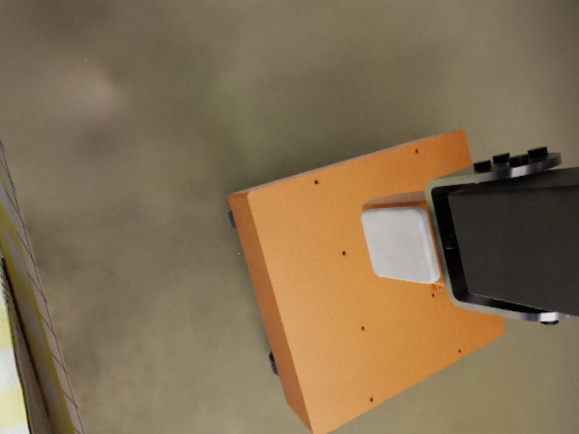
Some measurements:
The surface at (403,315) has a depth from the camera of 95.3 centimetres.
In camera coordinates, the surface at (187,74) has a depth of 103.2 centimetres.
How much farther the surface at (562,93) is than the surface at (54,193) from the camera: 74.9 centimetres.
